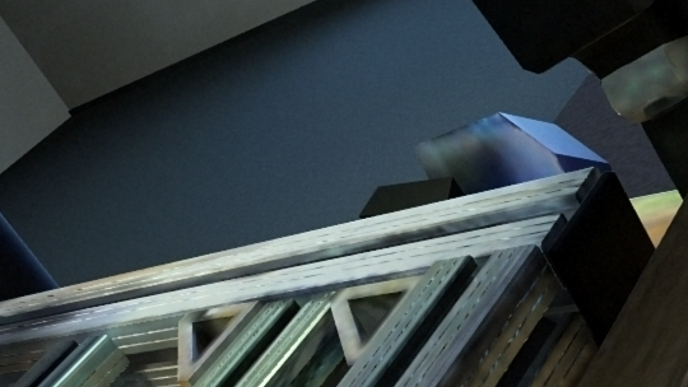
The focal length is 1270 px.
(1) Range to point 680,218?
Solution: 8.1 in
(2) Tell me the distance from the viewpoint to point 535,36.
Solution: 9.3 in
(3) What's the distance from my viewpoint to point 348,315?
Solution: 14.2 in
(4) Tell me the distance between the camera and point 247,364.
Solution: 15.0 in
(5) For point 94,303 and point 612,217, how much farther from the camera is the first?
Solution: 6.7 in
(6) If I'm looking through this camera, how far away is point 617,227?
Solution: 13.5 in
(7) Measure the straight-line distance from point 94,303 to point 680,218.
Solution: 13.5 in
